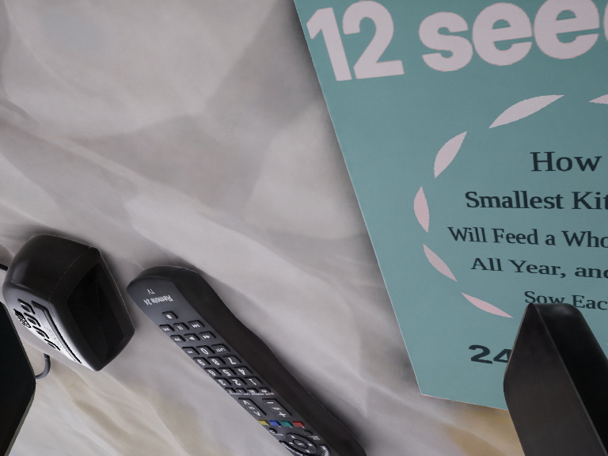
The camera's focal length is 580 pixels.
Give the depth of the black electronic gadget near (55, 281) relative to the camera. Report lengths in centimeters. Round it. 33
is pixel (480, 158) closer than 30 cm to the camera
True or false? true
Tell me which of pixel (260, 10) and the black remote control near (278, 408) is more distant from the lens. black remote control near (278, 408)
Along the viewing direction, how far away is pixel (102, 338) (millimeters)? 378
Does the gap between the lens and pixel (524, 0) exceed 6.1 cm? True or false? true
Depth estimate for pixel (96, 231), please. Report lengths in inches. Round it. 13
